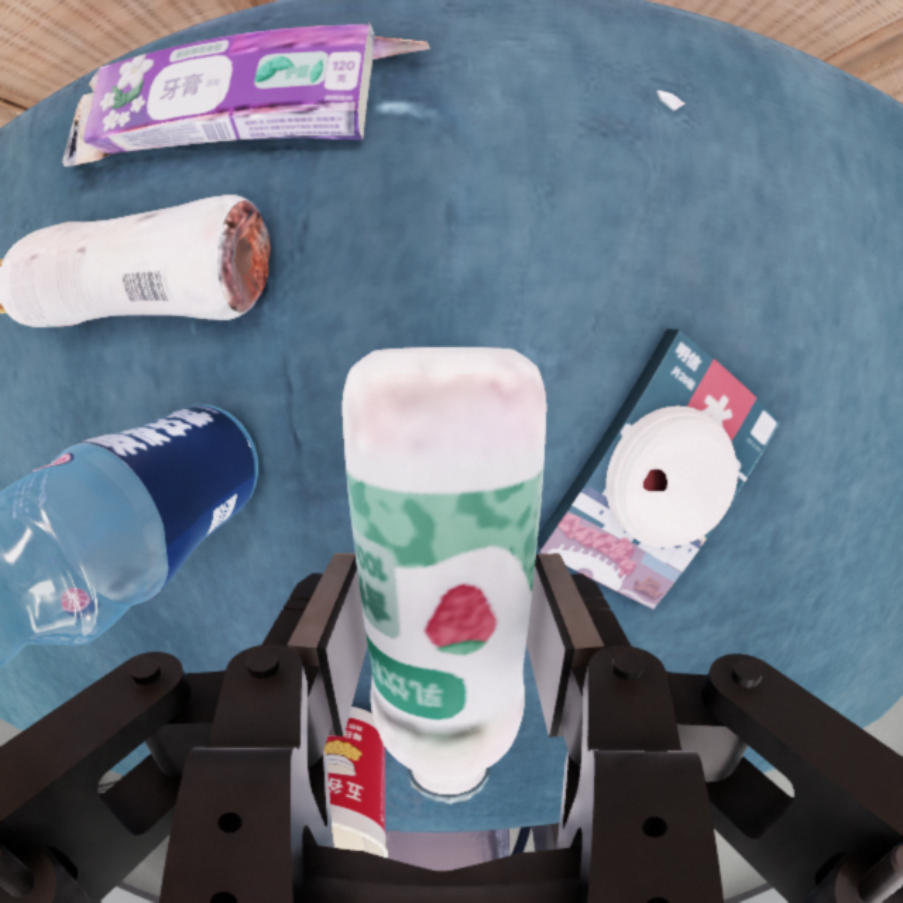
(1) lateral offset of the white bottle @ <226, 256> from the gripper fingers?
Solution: left by 0.100 m
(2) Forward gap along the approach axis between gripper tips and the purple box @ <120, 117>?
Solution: 0.127 m
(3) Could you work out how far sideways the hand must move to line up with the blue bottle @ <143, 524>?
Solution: left by 0.112 m
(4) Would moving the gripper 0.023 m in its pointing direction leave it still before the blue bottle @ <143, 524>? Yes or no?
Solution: yes
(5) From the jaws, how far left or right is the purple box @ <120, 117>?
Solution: left by 0.195 m
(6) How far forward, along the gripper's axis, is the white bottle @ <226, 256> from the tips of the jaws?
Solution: 0.105 m
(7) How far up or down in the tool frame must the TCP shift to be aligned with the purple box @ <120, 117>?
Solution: up by 0.207 m
